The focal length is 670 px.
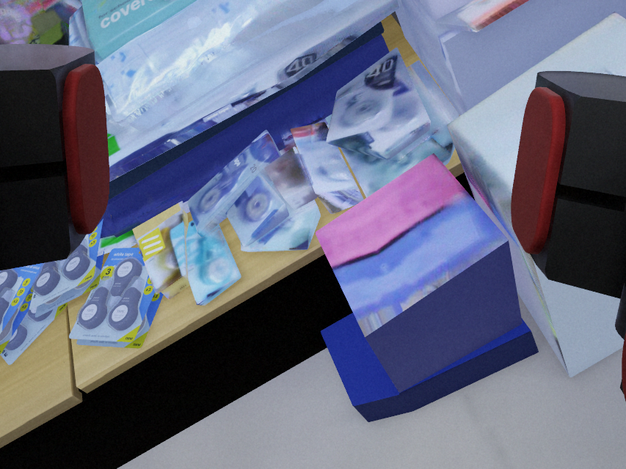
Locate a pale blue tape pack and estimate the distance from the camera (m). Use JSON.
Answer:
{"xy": [372, 127], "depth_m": 0.964}

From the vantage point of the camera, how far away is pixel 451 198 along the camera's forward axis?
82.4 cm

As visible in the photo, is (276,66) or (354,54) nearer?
(276,66)

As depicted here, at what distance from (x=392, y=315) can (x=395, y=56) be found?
466 mm

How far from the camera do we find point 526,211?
14.8 centimetres

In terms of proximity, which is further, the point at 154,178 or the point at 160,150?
the point at 154,178

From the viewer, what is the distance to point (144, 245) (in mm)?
1057

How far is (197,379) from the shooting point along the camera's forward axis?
107.0 cm

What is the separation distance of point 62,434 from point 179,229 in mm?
368

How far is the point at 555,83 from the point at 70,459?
1.13 metres

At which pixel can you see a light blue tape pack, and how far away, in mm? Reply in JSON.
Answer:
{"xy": [252, 223], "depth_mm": 966}

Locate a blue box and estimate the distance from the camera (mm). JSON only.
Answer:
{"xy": [372, 390], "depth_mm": 970}

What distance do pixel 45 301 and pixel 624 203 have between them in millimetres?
1049

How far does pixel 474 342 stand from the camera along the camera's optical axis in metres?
0.91

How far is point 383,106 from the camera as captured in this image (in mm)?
983

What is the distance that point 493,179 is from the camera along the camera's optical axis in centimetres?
77.0

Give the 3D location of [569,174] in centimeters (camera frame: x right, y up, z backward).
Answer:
(5.0, 1.2, -13.0)

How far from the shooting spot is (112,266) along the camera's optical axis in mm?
1064

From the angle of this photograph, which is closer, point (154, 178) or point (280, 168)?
point (280, 168)

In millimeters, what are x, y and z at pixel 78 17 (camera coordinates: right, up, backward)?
(-378, 350, -1091)
